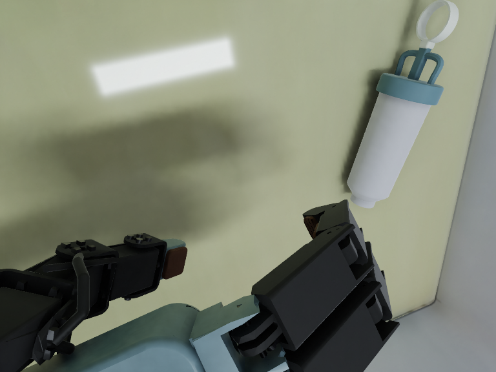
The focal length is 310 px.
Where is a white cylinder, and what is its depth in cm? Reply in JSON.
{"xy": [374, 174], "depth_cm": 30.3}
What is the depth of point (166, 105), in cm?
25.2
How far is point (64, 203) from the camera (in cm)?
26.1
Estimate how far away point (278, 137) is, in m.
0.298
